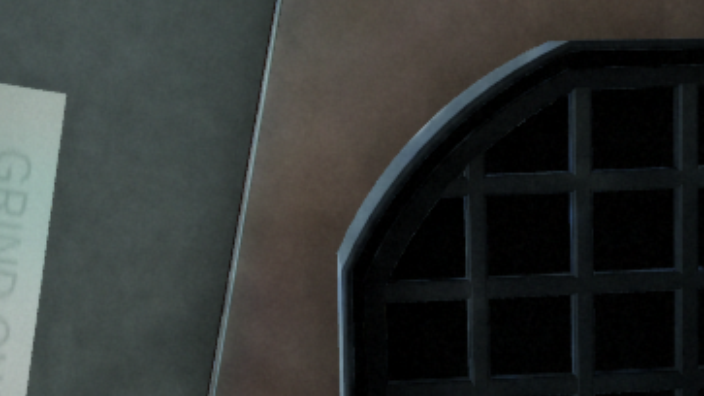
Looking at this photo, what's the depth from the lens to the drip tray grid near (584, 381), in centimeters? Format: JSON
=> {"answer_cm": 17.6}
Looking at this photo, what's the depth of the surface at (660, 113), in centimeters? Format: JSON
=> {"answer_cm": 18.6}
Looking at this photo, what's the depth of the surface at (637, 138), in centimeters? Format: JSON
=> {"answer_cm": 18.6}
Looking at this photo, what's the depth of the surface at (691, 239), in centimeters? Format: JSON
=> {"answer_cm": 17.4}
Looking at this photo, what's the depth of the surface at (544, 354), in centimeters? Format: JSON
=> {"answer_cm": 18.9}
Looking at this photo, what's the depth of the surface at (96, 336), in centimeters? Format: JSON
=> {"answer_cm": 21.8}
